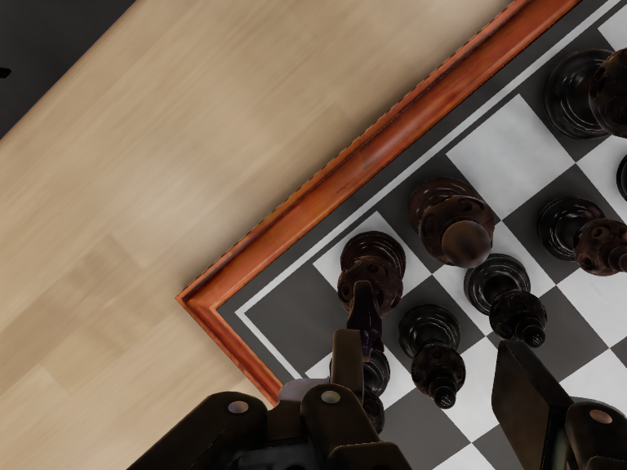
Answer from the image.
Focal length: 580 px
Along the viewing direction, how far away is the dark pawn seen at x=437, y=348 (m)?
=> It's 0.231 m away.
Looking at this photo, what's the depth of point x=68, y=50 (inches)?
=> Estimated at 50.5 in.
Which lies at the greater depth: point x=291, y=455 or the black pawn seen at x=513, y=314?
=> The black pawn seen at x=513, y=314 is deeper.
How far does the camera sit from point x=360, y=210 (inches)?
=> Estimated at 10.5 in.
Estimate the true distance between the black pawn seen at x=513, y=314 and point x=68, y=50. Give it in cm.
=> Close to 130.6 cm.
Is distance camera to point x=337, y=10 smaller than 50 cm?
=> Yes
